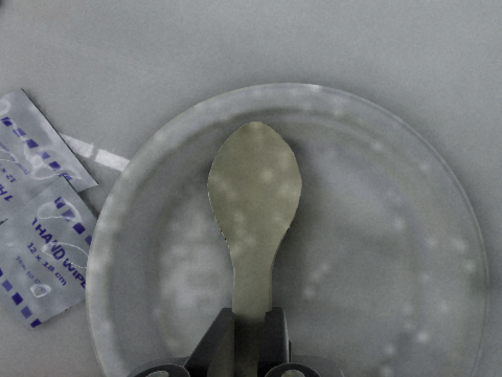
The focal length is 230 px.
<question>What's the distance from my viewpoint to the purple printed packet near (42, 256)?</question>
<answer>About 9.6 centimetres.</answer>
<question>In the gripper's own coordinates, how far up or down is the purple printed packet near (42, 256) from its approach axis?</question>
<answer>The up/down offset of the purple printed packet near (42, 256) from the tool axis, in the end effector's frame, is 2.8 centimetres up.</answer>
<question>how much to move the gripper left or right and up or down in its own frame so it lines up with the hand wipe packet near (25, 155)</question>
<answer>The alignment correction needed for the hand wipe packet near (25, 155) in gripper coordinates is 10.2 centimetres left and 7.1 centimetres up.</answer>
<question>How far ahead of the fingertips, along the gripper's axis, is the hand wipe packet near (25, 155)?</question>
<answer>Approximately 0.7 centimetres.</answer>
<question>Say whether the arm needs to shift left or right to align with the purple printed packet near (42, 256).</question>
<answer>Left for the purple printed packet near (42, 256).</answer>
